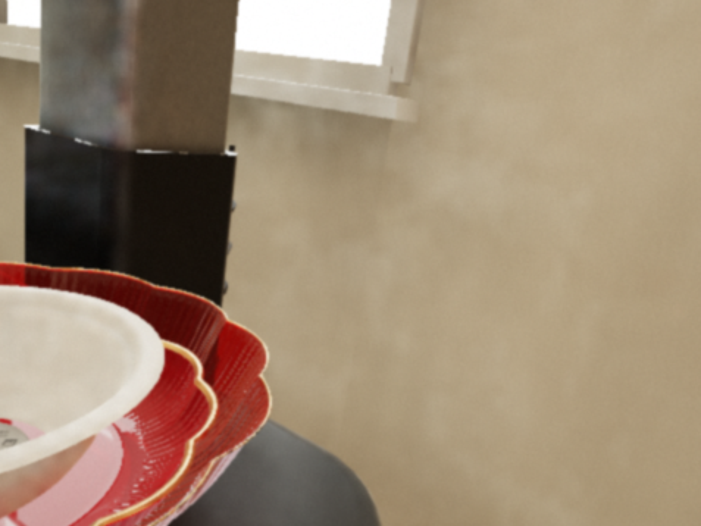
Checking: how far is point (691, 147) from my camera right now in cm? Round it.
77 cm
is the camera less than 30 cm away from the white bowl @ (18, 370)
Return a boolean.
True
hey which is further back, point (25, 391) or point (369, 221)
Point (369, 221)
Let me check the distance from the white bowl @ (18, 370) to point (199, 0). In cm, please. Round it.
36 cm
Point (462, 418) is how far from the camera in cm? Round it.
101 cm
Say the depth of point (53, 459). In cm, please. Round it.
16 cm
